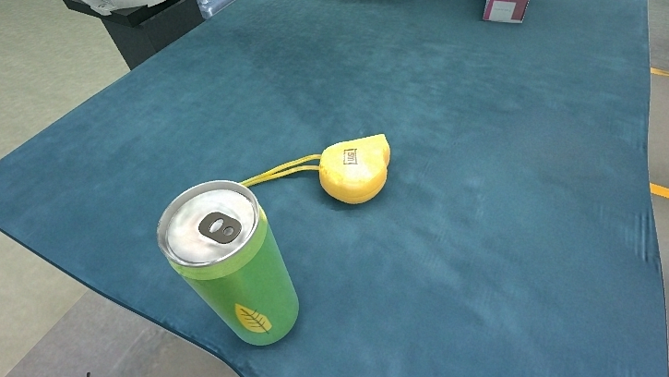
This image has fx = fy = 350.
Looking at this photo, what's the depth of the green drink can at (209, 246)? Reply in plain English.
18.8 centimeters from the camera.
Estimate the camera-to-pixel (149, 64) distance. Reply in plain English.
About 58.0 centimeters from the camera.
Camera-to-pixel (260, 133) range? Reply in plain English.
45.6 centimeters or so.
